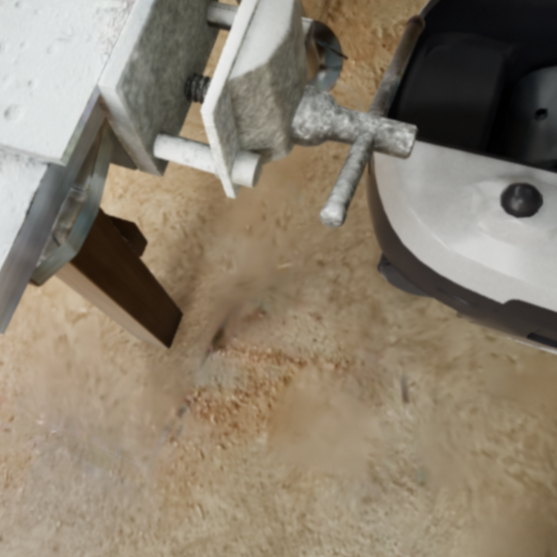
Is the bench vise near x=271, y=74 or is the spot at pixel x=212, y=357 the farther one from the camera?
The spot at pixel x=212, y=357
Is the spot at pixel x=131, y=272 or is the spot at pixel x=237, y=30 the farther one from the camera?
The spot at pixel x=131, y=272
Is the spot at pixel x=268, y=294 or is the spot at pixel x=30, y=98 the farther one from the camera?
The spot at pixel x=268, y=294
